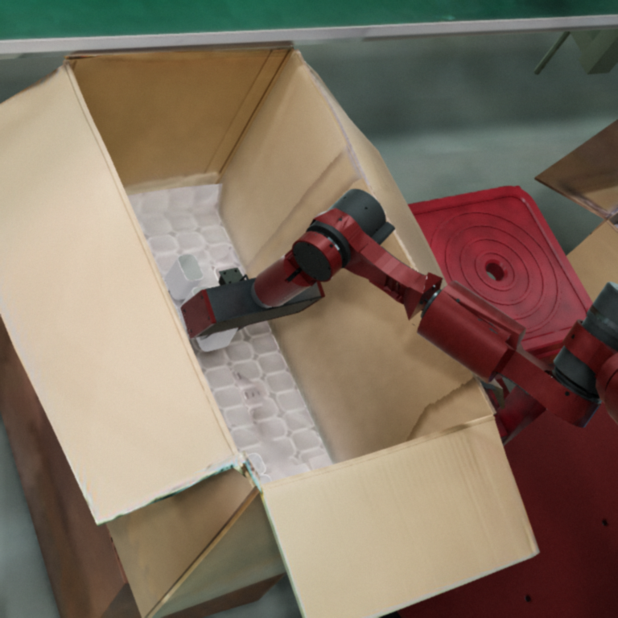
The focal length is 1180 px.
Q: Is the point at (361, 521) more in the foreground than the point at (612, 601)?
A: yep
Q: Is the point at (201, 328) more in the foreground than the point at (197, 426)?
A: nope
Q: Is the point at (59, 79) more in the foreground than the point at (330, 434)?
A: yep
